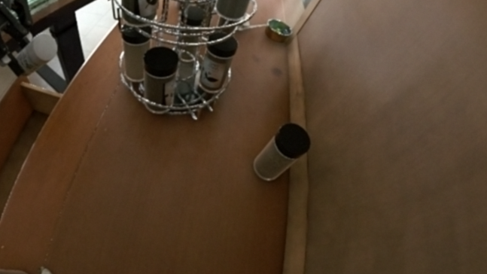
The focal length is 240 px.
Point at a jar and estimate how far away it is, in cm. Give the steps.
Location: (159, 58)
Edges: (143, 73), (175, 77)
Span in the image = sqrt((175 - 143)^2 + (77 - 73)^2) = 32 px
Physical span: about 4.1 cm
Depth = focal length * physical span / span in the image = 240 * 4.1 / 32 = 30.7 cm
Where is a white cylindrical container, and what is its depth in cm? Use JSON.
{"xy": [25, 65], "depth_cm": 24.8}
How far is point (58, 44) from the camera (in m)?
0.726
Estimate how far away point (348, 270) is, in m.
0.166
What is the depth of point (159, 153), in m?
0.320
